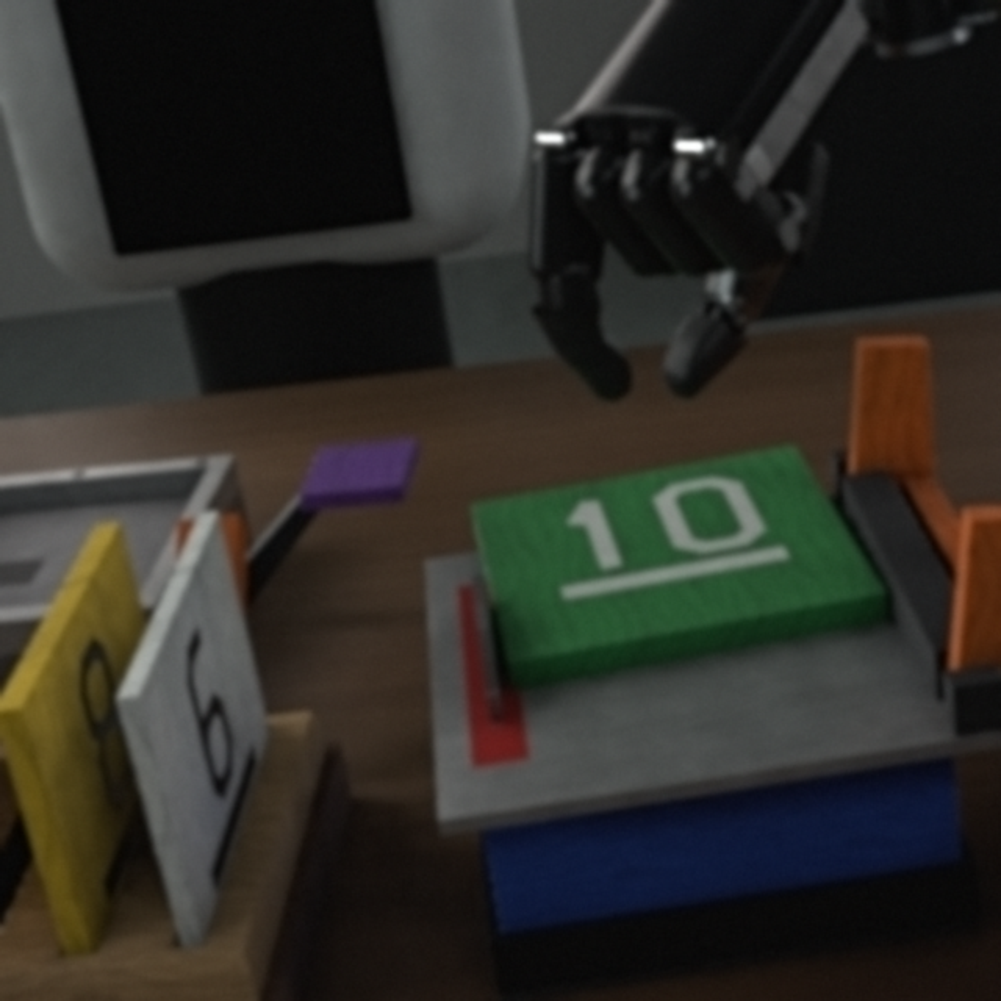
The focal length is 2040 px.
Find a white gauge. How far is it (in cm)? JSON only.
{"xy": [177, 696], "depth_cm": 57.3}
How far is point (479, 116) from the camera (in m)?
1.039
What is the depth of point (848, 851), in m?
0.575
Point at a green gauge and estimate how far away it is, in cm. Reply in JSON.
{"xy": [631, 582], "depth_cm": 62.3}
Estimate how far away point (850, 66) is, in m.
0.577
